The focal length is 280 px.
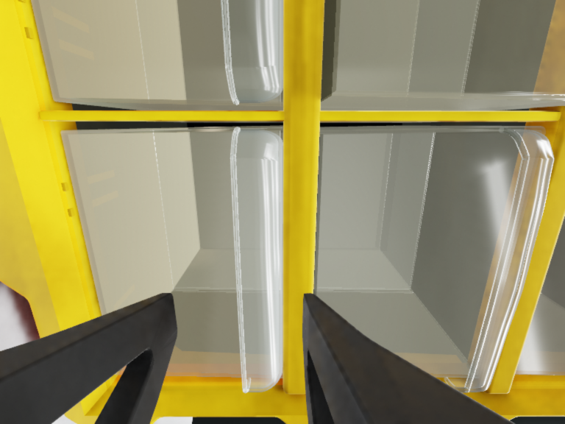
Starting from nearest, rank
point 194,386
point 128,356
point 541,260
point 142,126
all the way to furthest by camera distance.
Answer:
point 128,356 → point 541,260 → point 194,386 → point 142,126

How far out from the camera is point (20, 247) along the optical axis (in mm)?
100

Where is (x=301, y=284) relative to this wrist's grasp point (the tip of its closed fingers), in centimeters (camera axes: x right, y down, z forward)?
(2.0, 0.0, 3.2)

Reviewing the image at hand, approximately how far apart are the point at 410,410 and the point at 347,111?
86mm

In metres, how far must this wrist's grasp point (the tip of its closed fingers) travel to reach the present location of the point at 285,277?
0.035

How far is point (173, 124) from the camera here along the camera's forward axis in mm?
209

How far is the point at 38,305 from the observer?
0.107 meters

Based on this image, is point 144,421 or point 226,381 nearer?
point 144,421

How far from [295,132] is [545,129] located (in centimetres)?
8.9

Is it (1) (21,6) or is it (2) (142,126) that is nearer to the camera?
(1) (21,6)

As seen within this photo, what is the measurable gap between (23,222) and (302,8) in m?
0.116

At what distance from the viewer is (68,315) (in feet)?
0.369

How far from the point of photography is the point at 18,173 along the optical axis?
0.093m

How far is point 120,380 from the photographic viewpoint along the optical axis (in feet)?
0.207

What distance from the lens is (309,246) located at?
107 millimetres

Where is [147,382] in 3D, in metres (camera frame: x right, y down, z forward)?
(-0.030, 0.038, 0.063)

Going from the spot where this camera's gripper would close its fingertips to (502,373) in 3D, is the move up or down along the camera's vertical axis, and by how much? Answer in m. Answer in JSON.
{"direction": "down", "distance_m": 0.043}

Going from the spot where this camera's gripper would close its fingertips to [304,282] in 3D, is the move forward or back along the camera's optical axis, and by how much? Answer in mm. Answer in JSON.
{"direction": "forward", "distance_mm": 32}

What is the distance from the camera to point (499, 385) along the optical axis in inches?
5.01

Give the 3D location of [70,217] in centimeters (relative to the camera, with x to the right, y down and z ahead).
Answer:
(-8.1, 0.2, 10.7)

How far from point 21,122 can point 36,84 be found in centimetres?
1.4

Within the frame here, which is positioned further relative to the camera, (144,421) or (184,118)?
(184,118)

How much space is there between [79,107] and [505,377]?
8.48 inches

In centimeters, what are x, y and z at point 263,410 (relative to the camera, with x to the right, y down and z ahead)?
(-0.9, 8.9, 12.6)

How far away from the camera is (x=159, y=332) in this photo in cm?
6.9

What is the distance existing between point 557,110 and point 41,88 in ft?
0.573

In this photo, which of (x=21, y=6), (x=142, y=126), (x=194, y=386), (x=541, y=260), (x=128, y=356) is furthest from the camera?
(x=142, y=126)
